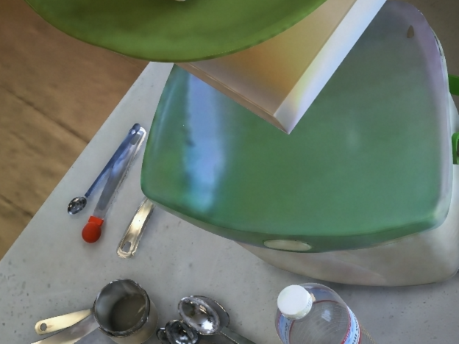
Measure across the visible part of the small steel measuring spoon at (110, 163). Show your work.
Physical size ≈ 8.9 cm
Edge pixels: (87, 197), (138, 124)
Size in the image = √((138 − 87)² + (197 − 124)²) = 89 px
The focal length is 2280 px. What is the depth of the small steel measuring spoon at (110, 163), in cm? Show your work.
Depth = focal length × physical size ÷ size in the image = 2280 × 8.9 ÷ 89 = 228.0 cm
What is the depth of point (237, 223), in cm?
193.9
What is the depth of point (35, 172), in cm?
336.6
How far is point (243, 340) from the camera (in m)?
2.117
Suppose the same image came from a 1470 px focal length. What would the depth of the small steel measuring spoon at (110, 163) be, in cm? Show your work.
Depth = focal length × physical size ÷ size in the image = 1470 × 8.9 ÷ 89 = 147.0 cm
